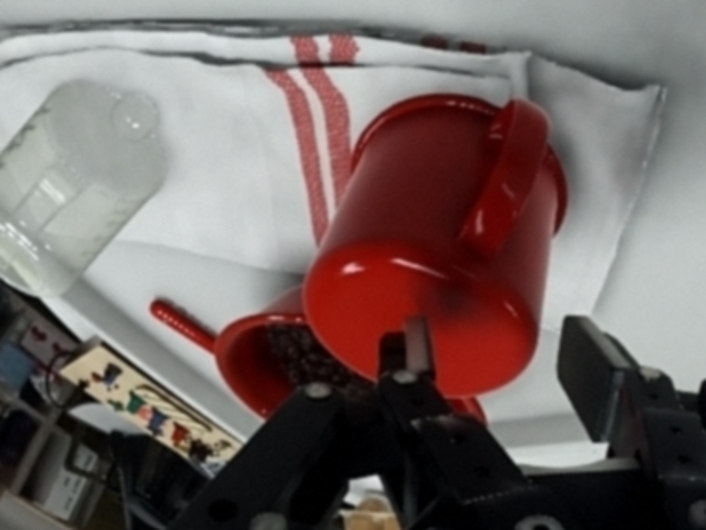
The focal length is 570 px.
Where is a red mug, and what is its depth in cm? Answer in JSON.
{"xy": [426, 217], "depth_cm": 16.3}
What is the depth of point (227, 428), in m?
0.505
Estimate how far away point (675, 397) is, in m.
0.111
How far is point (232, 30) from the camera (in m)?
0.203
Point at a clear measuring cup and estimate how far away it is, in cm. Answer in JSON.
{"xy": [83, 205], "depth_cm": 22.7}
